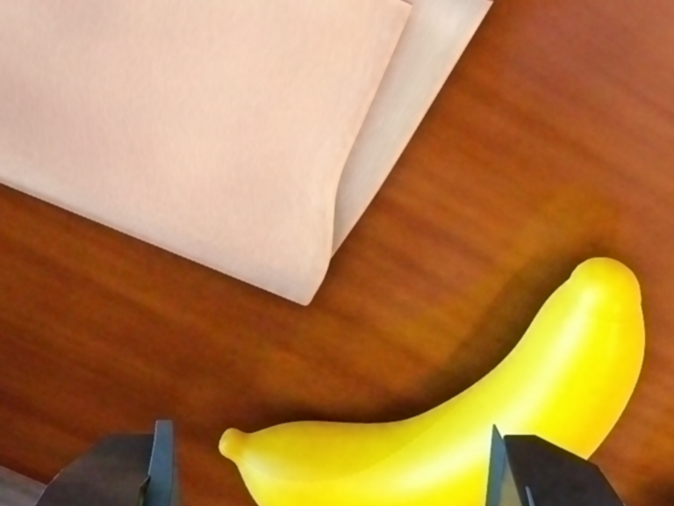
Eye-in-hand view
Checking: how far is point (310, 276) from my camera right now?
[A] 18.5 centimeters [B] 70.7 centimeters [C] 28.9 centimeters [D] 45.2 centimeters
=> A
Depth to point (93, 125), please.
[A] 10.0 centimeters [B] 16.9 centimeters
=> B
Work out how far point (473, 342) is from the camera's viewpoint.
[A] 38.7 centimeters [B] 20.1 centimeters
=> B
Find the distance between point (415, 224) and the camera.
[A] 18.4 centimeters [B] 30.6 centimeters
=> A
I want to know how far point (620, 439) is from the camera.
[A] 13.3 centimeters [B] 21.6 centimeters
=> B
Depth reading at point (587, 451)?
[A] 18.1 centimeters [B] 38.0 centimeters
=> A
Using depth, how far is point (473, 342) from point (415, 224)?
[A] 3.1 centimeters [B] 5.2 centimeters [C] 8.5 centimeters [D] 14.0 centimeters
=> A
